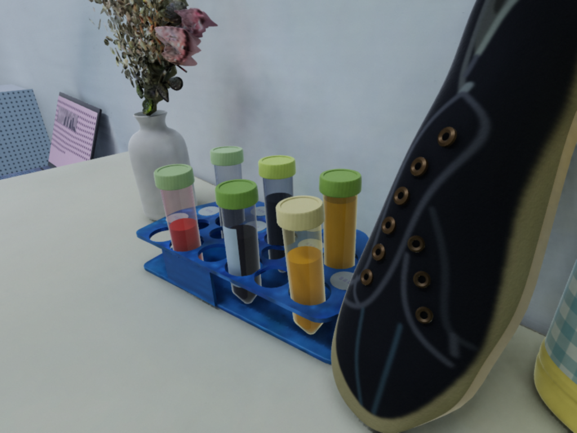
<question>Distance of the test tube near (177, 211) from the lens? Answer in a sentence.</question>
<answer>The camera is separated from the test tube near (177, 211) by 32.4 centimeters.</answer>
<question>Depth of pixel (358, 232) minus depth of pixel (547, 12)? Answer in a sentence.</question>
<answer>Subtracting the depth of pixel (547, 12) from that of pixel (358, 232) gives 18.8 centimeters.</answer>
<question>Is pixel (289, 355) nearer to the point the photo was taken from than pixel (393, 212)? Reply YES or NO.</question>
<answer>NO</answer>
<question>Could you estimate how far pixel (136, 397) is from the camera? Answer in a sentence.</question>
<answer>Pixel (136, 397) lies at roughly 25.5 centimeters from the camera.</answer>
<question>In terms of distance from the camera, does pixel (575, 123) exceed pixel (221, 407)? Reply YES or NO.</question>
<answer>NO</answer>
